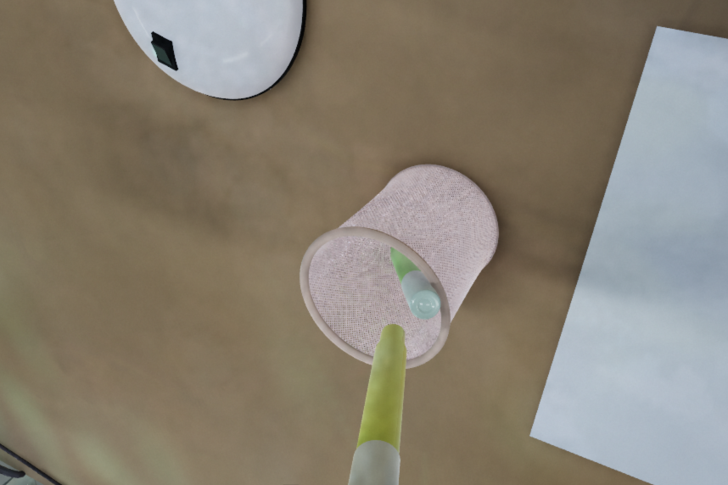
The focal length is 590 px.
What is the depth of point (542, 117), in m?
0.324
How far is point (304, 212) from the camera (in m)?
0.429
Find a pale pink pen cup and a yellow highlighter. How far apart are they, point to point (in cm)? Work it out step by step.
Pale pink pen cup: at (441, 229), depth ≈ 31.6 cm
Yellow highlighter: at (382, 387), depth ≈ 21.9 cm
Offset in the image plane ≈ 7.1 cm
Depth offset = 31.6 - 21.9 = 9.7 cm
Distance = √(offset in the image plane² + depth offset²) = √(7.1² + 9.7²) = 12.0 cm
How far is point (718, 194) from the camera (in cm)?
30.5
